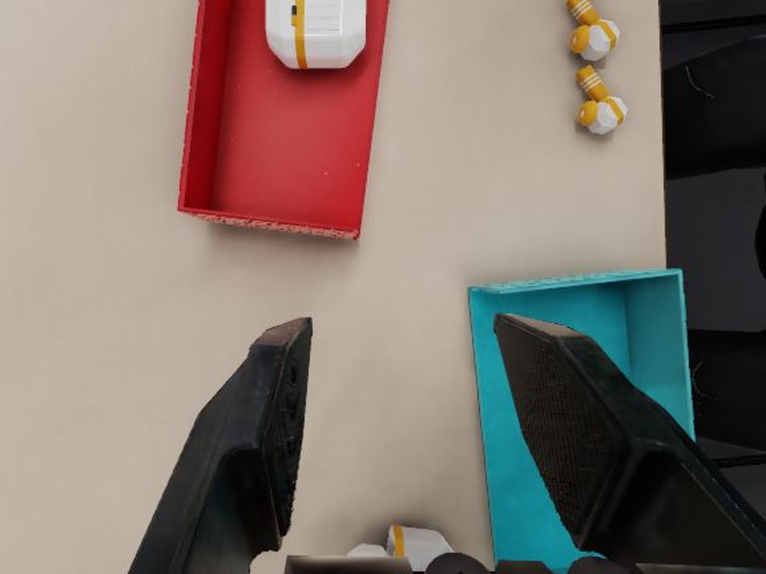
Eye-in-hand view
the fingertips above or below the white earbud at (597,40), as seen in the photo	below
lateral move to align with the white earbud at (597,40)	91mm right
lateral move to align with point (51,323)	163mm left
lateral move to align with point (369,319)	6mm left
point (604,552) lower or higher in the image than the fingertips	lower
